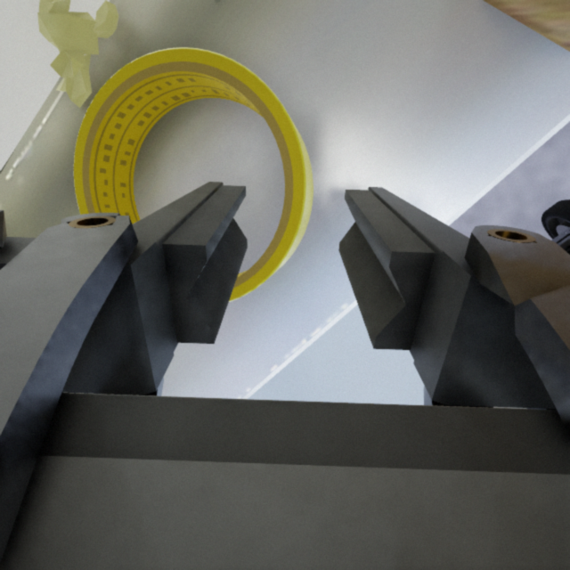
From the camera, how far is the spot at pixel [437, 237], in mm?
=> about 61 millimetres
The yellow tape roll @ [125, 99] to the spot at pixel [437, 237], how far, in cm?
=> about 13.1 centimetres
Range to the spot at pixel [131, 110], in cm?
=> about 13.7 centimetres
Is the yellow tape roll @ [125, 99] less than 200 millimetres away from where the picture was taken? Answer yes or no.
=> yes
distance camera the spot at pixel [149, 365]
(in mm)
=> about 53 millimetres
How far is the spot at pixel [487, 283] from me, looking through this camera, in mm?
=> about 40 millimetres
